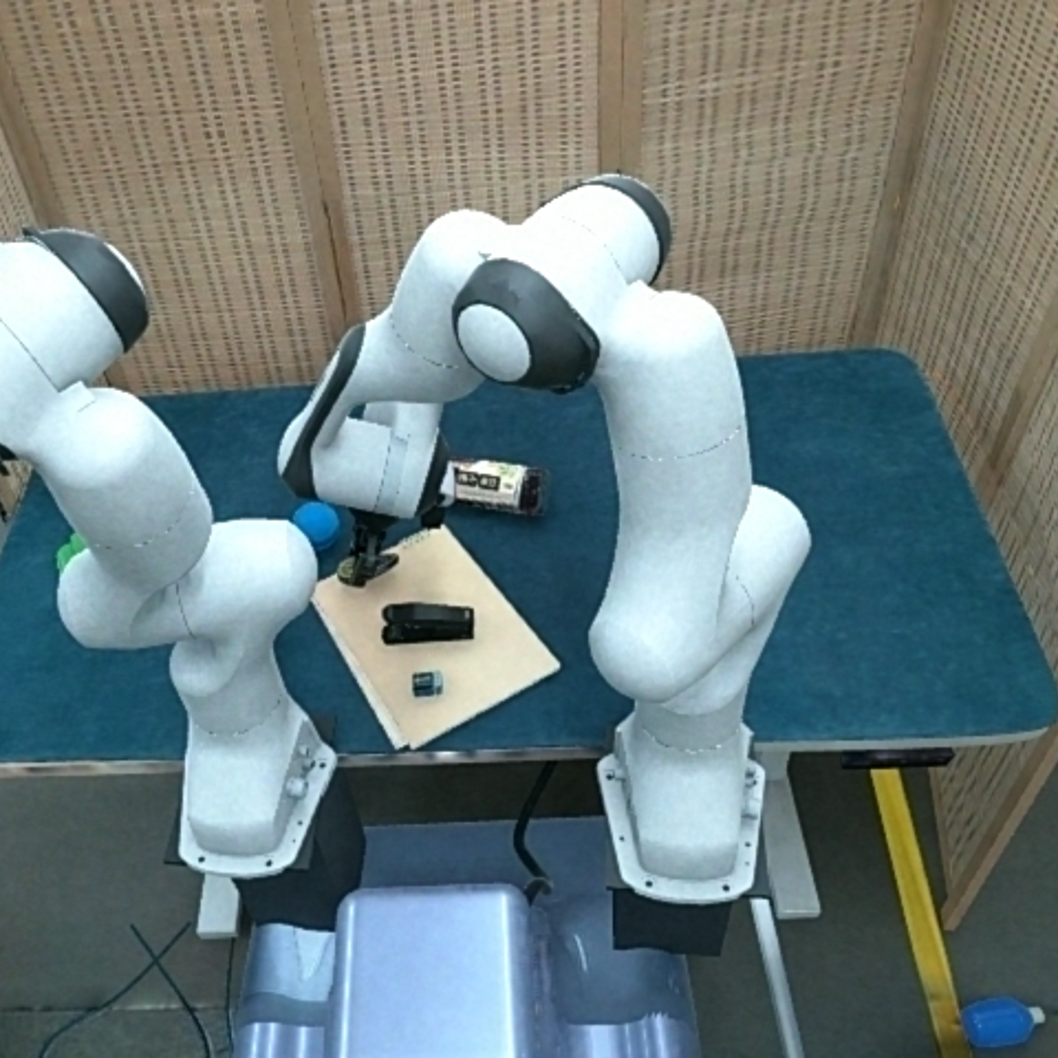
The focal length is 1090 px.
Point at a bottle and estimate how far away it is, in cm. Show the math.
Pixel: (986, 1023)
Edges: (963, 1028), (1044, 1014)
Size in the image = √((1044 − 963)² + (1028 − 1014)²) = 82 px
Physical size ≈ 12.4 cm
Depth = focal length × physical size ÷ size in the image = 1090 × 12.4 ÷ 82 = 164.8 cm
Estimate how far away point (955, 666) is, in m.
1.31
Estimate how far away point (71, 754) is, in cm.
136.8
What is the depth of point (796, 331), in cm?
208.3
